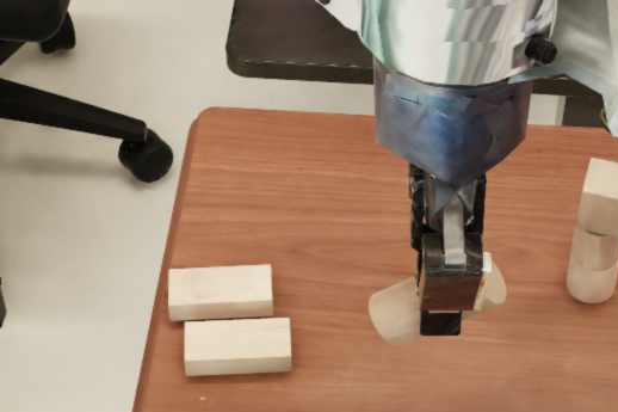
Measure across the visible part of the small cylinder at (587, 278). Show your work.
True span ≈ 2.9 cm
Edges: (566, 278), (616, 278)
Span in the image = 616 - 566 = 50 px
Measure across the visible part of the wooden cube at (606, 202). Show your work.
True span ≈ 4.1 cm
Edges: (600, 233), (615, 162)
Span in the image = sqrt((615 - 600)^2 + (233 - 162)^2) = 73 px
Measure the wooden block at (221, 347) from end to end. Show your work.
True span ≈ 5.9 cm
Edges: (185, 349), (290, 344)
Span in the image = sqrt((290 - 185)^2 + (349 - 344)^2) = 105 px
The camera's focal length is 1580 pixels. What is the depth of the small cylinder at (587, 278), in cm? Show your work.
Depth = focal length * true span / span in the image = 1580 * 2.9 / 50 = 91.6 cm
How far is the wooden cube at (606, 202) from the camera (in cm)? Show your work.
Depth = focal length * true span / span in the image = 1580 * 4.1 / 73 = 88.7 cm
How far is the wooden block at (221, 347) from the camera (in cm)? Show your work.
Depth = focal length * true span / span in the image = 1580 * 5.9 / 105 = 88.8 cm
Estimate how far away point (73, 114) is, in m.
1.97
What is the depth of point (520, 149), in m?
1.02
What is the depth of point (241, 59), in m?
1.13
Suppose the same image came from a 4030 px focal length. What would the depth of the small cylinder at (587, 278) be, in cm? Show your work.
Depth = focal length * true span / span in the image = 4030 * 2.9 / 50 = 233.7 cm
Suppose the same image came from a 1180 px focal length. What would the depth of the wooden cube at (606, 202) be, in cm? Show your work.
Depth = focal length * true span / span in the image = 1180 * 4.1 / 73 = 66.3 cm
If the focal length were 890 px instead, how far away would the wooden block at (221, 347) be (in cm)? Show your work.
Depth = focal length * true span / span in the image = 890 * 5.9 / 105 = 50.0 cm
